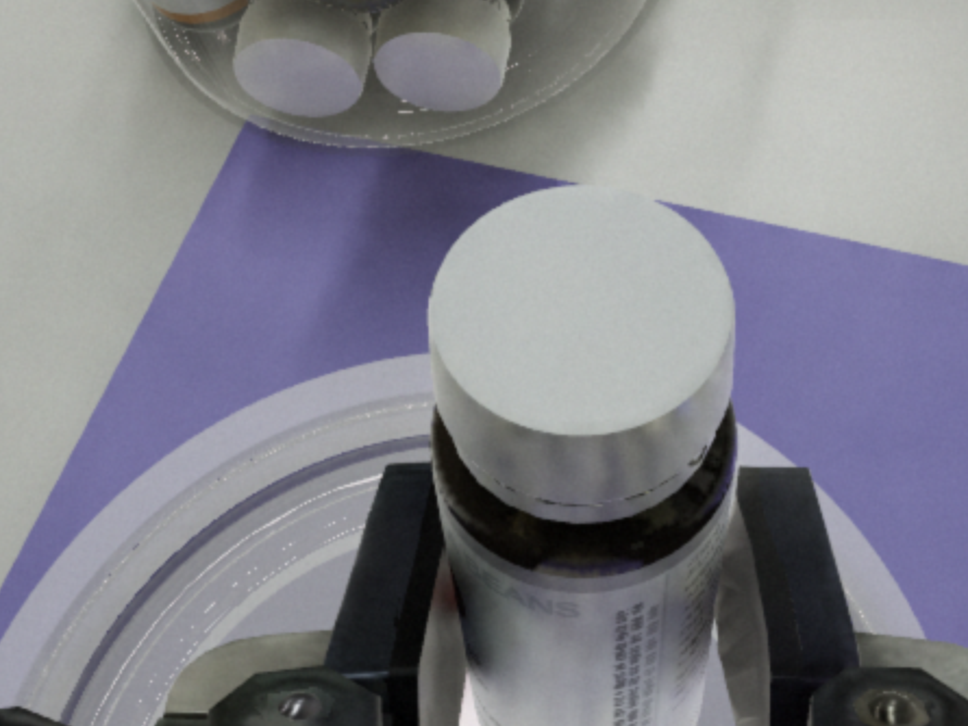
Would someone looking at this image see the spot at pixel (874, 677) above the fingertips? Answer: no
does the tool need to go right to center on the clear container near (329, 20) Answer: no
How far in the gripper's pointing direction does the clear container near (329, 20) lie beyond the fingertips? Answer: 0.106 metres
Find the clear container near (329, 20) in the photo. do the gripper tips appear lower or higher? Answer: lower
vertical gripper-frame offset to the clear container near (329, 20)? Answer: up by 0.030 metres
